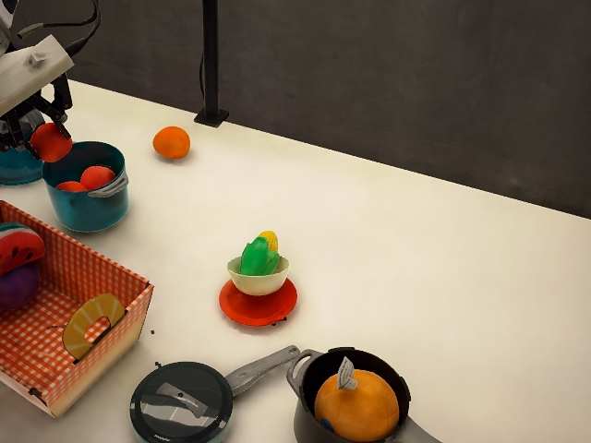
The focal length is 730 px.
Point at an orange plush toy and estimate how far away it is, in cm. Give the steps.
Position in the image: (360, 413)
Edge pixels: (341, 436), (377, 375)
Size in the image = √((377 − 341)² + (436 − 375)²) = 71 px
Actual size ≈ 7.2 cm
Distance = focal length × actual size / size in the image = 730 × 7.2 / 71 = 74.0 cm
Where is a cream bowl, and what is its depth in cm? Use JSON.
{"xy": [244, 284], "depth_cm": 91.9}
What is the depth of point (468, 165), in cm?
176.8
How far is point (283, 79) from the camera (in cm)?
169.3
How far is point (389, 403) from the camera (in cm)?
73.5
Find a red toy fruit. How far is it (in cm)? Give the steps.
Position in the image: (47, 136)
Edge pixels: (33, 129), (64, 156)
Size in the image = √((64 − 33)² + (156 − 129)²) = 41 px
Actual size ≈ 5.3 cm
Distance = focal length × actual size / size in the image = 730 × 5.3 / 41 = 94.4 cm
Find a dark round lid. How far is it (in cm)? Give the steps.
Position in the image: (181, 404)
Edge pixels: (130, 402), (233, 402)
Size in the image = 233 − 130 = 103 px
Actual size ≈ 11.4 cm
Distance = focal length × actual size / size in the image = 730 × 11.4 / 103 = 80.8 cm
